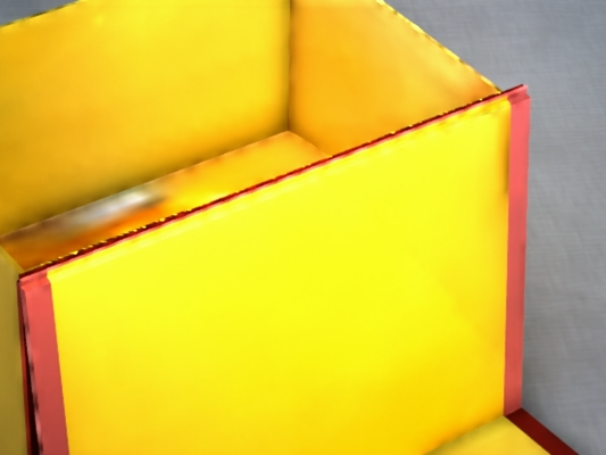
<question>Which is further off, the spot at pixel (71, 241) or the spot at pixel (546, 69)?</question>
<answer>the spot at pixel (546, 69)</answer>
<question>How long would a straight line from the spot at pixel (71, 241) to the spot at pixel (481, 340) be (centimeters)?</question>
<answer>11.0 cm</answer>
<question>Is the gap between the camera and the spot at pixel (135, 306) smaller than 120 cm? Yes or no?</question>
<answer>yes</answer>
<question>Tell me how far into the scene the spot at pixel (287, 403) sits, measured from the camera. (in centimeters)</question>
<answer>55.2 cm</answer>
